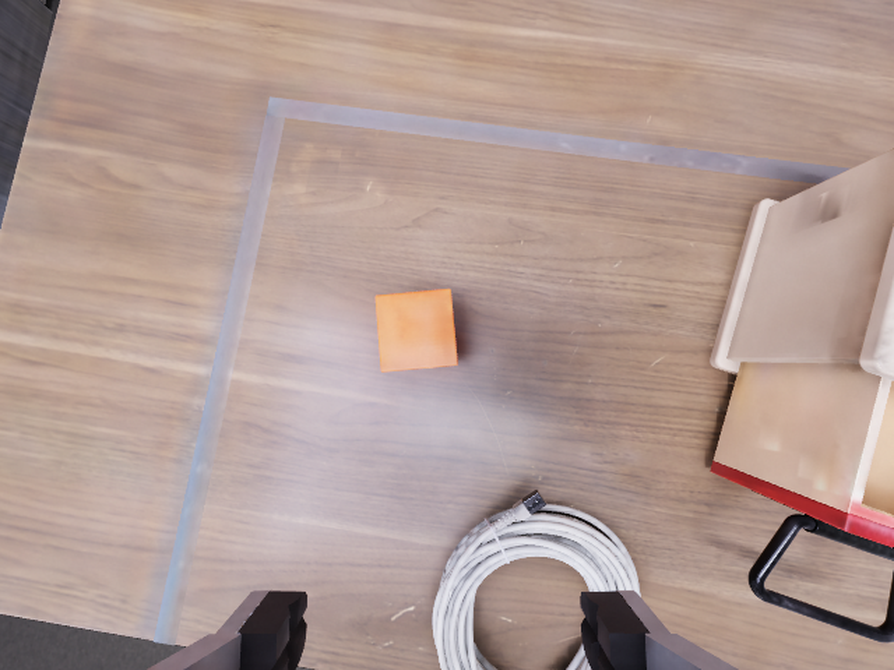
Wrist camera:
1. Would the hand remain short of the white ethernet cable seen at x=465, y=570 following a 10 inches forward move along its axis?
no
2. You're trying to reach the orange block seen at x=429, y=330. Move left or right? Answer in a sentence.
To reach the orange block seen at x=429, y=330, the hand has to go left.
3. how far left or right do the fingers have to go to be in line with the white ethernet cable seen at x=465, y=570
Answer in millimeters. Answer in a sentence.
The horizontal offset in the image from the tool tip to the white ethernet cable seen at x=465, y=570 is 15 millimeters to the right.
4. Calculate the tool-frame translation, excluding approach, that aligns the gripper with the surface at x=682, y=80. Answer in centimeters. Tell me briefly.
Shift 21.1 centimeters to the right and 32.2 centimeters up.
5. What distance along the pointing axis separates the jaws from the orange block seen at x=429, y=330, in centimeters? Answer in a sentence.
Only counting the approach direction, the orange block seen at x=429, y=330 is forward of the fingertip plane by 12.5 centimeters.
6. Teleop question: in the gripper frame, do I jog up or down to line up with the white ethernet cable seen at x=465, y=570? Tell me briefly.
Move the gripper down.
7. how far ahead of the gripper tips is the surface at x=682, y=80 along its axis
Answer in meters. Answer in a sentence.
The approach depth from the fingertips to the surface at x=682, y=80 is about 0.173 meters.
